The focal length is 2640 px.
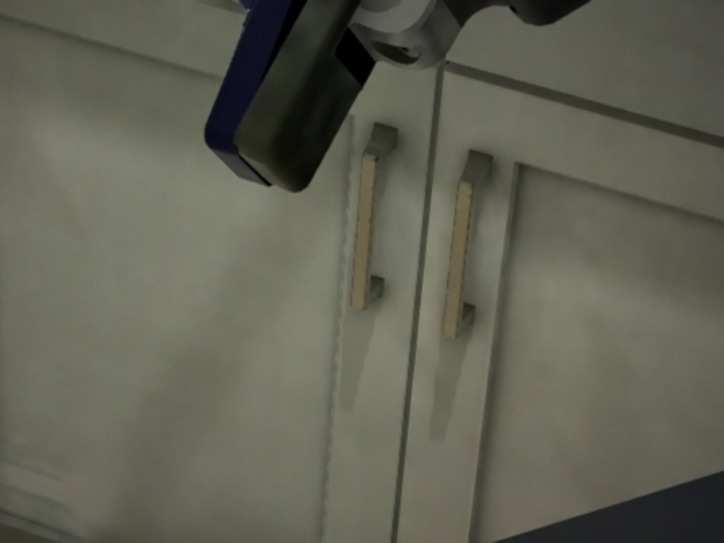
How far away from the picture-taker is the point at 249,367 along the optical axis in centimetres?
201.8

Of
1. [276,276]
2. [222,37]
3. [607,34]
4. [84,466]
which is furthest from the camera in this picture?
[84,466]

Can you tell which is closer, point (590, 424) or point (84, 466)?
point (590, 424)

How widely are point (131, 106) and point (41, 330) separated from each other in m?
0.25

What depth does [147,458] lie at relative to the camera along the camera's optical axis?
6.958 ft

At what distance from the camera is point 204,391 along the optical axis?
2.05 m

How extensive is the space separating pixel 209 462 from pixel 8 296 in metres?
0.21

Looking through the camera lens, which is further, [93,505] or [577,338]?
[93,505]

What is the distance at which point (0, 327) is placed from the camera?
2.10m

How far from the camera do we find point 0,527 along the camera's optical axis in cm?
222.4

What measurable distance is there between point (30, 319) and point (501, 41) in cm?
52.4

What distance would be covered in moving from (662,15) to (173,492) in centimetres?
66.1

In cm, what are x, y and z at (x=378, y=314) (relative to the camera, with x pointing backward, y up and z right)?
(-192.2, -3.1, 1.2)

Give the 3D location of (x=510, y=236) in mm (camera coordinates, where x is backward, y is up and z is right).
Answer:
(-1847, 24, 103)

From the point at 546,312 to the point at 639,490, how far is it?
16.4 cm

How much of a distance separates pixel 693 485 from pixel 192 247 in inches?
30.18

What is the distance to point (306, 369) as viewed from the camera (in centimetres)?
199.7

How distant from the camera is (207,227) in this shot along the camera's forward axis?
1950 mm

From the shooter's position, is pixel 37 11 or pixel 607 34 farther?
pixel 37 11

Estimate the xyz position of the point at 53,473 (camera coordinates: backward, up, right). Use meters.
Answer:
(-2.174, -0.166, -0.253)

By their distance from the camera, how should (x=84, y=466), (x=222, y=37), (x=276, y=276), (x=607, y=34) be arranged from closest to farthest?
1. (x=607, y=34)
2. (x=222, y=37)
3. (x=276, y=276)
4. (x=84, y=466)

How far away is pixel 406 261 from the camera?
188.3 cm

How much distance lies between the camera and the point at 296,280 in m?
1.95
